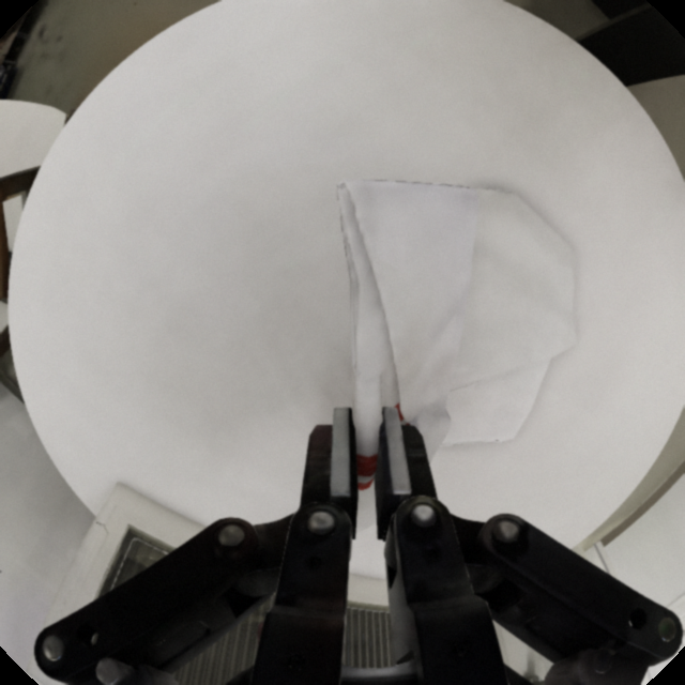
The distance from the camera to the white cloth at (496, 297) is 18 cm.
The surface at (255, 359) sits 22 cm from the camera.
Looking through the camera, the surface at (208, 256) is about 19 cm away.
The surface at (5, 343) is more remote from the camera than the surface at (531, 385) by 20 cm.
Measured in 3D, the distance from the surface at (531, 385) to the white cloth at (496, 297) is 9 cm.
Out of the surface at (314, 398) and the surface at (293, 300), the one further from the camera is the surface at (314, 398).
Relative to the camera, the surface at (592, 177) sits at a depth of 15 cm.
